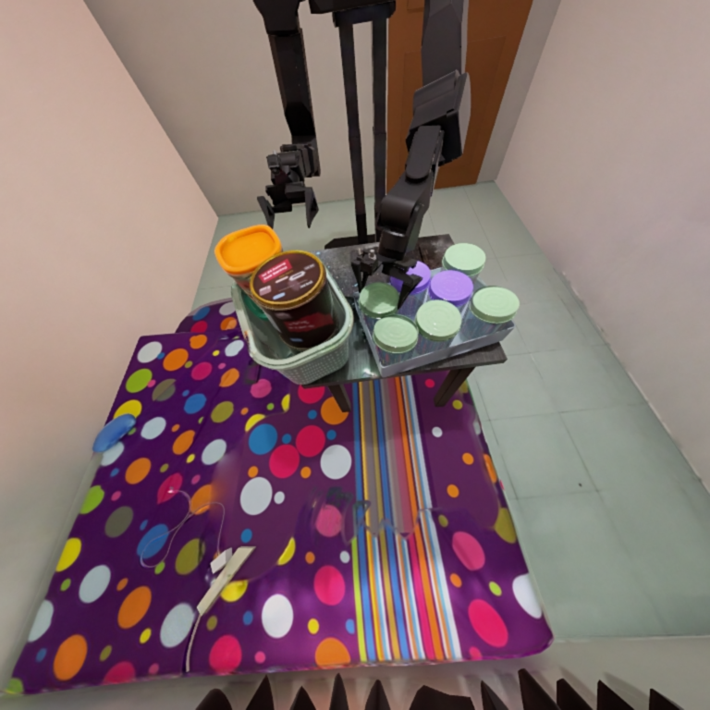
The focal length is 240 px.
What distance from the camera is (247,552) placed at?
814 mm

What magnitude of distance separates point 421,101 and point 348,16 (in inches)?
17.15

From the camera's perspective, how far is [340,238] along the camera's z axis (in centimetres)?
160.2

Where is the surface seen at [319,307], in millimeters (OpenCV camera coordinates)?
(-61, -82, 409)

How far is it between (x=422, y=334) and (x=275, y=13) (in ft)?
2.751

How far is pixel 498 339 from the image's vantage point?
1.914 ft

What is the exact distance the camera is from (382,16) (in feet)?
2.143

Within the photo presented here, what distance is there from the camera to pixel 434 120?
458 mm

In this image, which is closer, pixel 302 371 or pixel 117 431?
pixel 302 371

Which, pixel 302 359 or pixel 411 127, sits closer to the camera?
pixel 302 359

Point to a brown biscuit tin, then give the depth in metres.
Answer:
[305,330], 0.432 metres

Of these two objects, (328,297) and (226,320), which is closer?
(328,297)

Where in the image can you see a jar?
(468,323)

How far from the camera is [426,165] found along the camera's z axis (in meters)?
0.422

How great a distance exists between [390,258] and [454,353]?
27.5cm

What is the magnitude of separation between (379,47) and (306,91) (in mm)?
249

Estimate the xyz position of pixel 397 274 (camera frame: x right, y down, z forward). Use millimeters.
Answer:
(85, -160, 474)

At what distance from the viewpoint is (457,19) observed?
1.613 feet

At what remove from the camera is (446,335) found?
488mm
